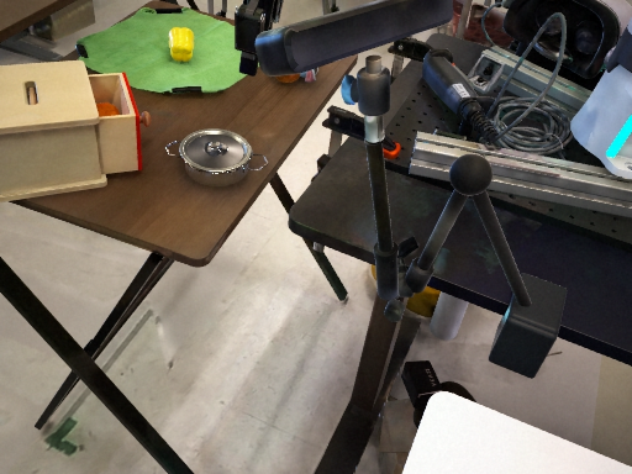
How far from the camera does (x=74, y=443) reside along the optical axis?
51.81 inches

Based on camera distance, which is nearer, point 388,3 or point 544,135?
point 388,3

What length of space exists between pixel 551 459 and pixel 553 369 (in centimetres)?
106.4

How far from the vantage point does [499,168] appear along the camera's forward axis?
0.764 metres

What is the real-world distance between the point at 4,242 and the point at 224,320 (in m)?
0.659

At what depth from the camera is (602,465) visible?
593mm

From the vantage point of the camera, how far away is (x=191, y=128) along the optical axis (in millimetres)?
974

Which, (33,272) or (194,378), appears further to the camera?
(33,272)

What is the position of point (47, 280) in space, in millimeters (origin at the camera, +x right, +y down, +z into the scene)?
(-695, 113, 1637)

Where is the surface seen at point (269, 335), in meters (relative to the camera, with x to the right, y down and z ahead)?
(-0.115, 0.244, 1.576)

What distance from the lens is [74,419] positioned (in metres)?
1.357

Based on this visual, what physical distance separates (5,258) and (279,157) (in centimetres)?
108.2

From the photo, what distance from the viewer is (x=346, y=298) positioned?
169.4cm

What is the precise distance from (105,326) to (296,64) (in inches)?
26.51

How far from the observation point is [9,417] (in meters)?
1.345

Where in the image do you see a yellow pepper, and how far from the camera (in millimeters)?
[184, 36], 1100 millimeters

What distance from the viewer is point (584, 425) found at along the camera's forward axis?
147.0cm

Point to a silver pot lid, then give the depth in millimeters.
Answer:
(198, 143), 890 millimeters

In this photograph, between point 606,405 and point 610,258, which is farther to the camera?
point 606,405
